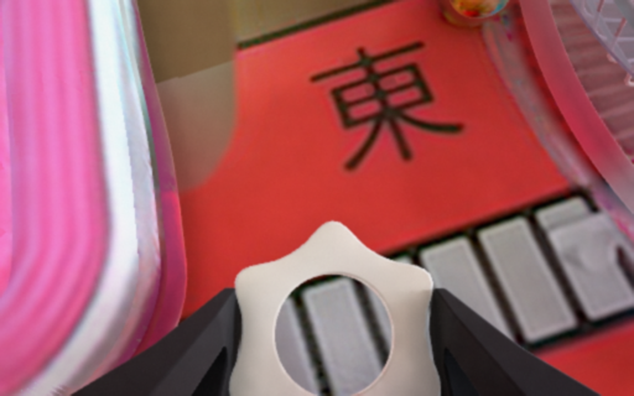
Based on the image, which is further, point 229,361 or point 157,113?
point 157,113

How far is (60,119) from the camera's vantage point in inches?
5.68

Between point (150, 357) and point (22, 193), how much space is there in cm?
8.8

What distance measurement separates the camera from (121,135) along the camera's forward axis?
0.502 feet

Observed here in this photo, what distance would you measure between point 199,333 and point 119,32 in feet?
0.47

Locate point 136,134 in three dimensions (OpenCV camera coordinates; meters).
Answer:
(-0.067, -0.024, 0.158)

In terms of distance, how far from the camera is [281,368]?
0.341ft

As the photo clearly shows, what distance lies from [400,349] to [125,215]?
0.10 metres

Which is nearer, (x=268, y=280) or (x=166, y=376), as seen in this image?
(x=166, y=376)

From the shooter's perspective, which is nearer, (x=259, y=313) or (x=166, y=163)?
(x=259, y=313)

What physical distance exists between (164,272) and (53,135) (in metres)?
0.06

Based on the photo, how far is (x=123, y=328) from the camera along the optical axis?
0.13m

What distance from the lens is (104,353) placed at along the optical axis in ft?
0.42

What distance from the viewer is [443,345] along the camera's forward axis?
9.9 cm

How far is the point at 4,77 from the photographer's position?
5.69 inches

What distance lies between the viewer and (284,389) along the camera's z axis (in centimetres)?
10.2

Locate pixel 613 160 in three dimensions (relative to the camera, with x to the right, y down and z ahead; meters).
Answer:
(0.105, -0.013, 0.151)
